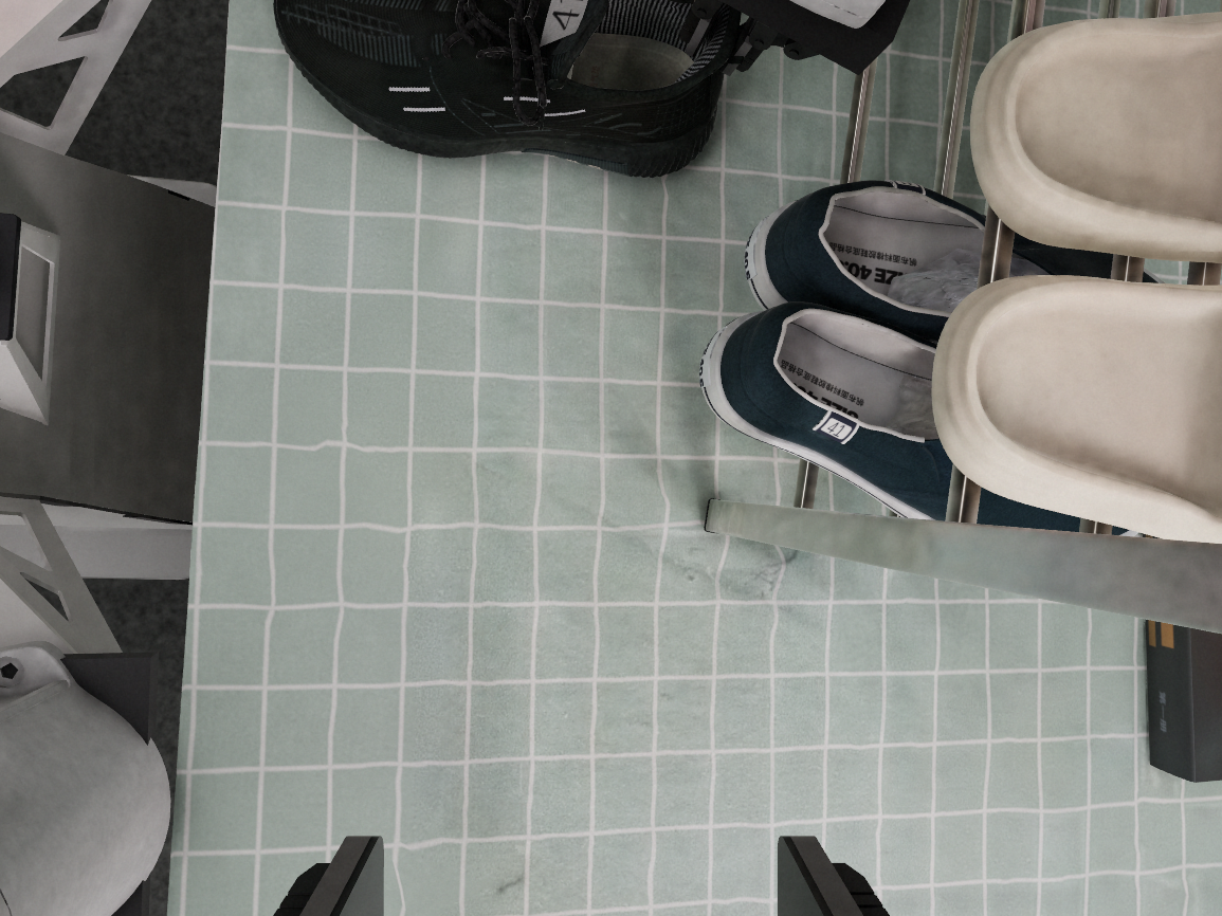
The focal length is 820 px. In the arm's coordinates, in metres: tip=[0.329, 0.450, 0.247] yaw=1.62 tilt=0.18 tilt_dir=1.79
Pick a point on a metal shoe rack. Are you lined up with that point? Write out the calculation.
Metal shoe rack: pixel (1219, 579)
Where the gripper would land: (480, 601)
Error right in the picture ≈ 0.147 m
Error up in the picture ≈ 0.059 m
Picture right, in the arm's axes = (cos(yaw), sin(yaw)) = (cos(1.62), sin(1.62)) = (-0.049, 0.999)
Picture up, in the arm's axes = (-sin(yaw), cos(yaw)) = (-0.999, -0.049)
Move = error right × picture right + error up × picture up = 0.147 × (-0.049, 0.999) + 0.059 × (-0.999, -0.049) = (-0.066, 0.144) m
Target = tip + move = (0.329, 0.450) + (-0.066, 0.144) = (0.263, 0.594) m
Distance to move = √((-0.066)² + 0.144²) = 0.158 m
Lined up (within 0.02 m)? 0.158 ≥ 0.02, so no
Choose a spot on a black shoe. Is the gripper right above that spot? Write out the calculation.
Black shoe: pixel (492, 85)
Where the gripper would land: (480, 601)
Error right in the picture ≈ 0.000 m
Error up in the picture ≈ 0.293 m
Picture right, in the arm's axes = (cos(yaw), sin(yaw)) = (cos(1.62), sin(1.62)) = (-0.049, 0.999)
Picture up, in the arm's axes = (-sin(yaw), cos(yaw)) = (-0.999, -0.049)
Move = error right × picture right + error up × picture up = 0.000 × (-0.049, 0.999) + 0.293 × (-0.999, -0.049) = (-0.293, -0.014) m
Target = tip + move = (0.329, 0.450) + (-0.293, -0.014) = (0.036, 0.436) m
Distance to move = √((-0.293)² + (-0.014)²) = 0.293 m
Lined up (within 0.02 m)? 0.293 ≥ 0.02, so no
